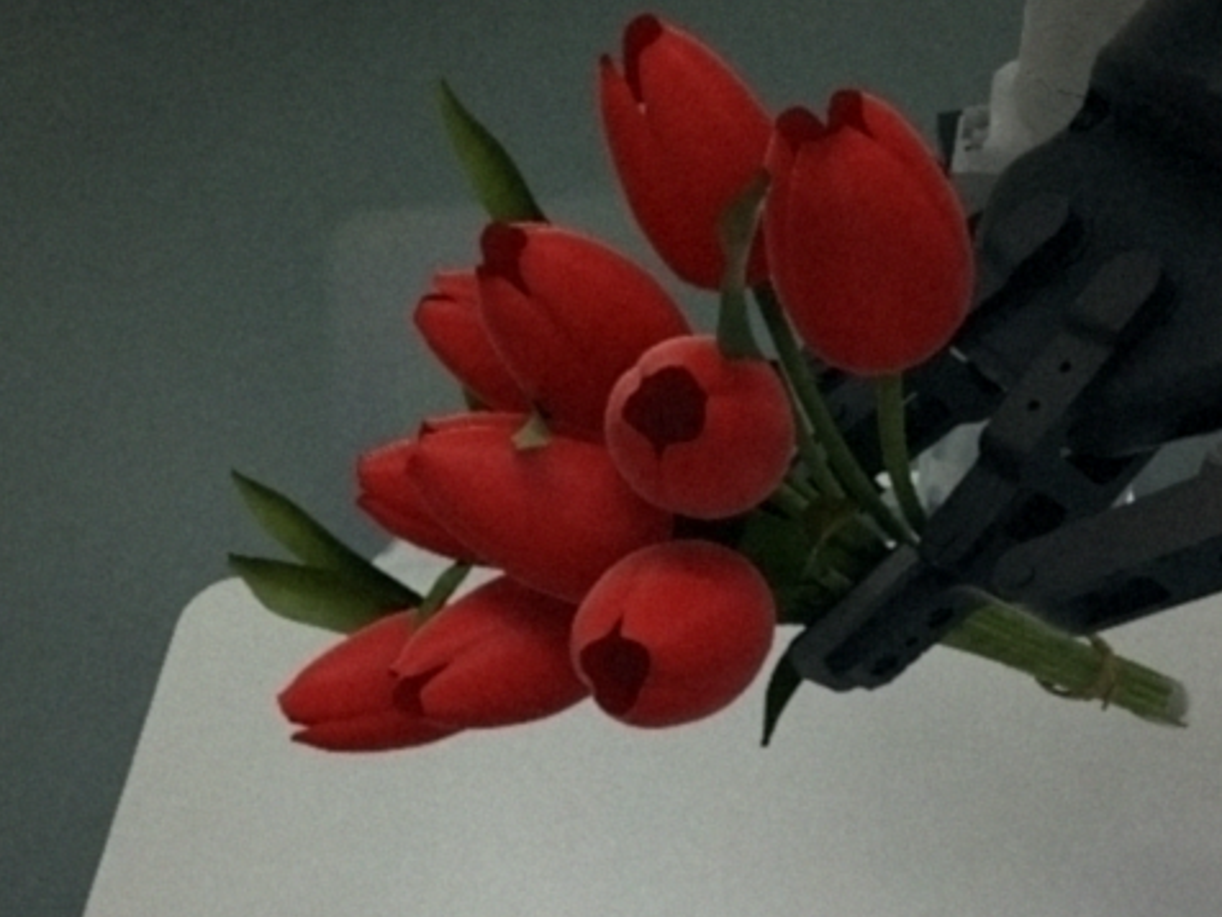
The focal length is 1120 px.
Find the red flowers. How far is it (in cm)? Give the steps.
Location: (589, 430)
Edge pixels: (453, 736), (786, 108)
Size in pixels = sqrt((786 - 453)^2 + (736 - 108)^2) = 711 px
Physical size: about 13.1 cm
Depth = focal length * physical size / size in pixels = 1120 * 13.1 / 711 = 20.6 cm
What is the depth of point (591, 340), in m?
0.206
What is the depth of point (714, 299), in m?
1.950
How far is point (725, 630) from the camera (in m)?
0.191
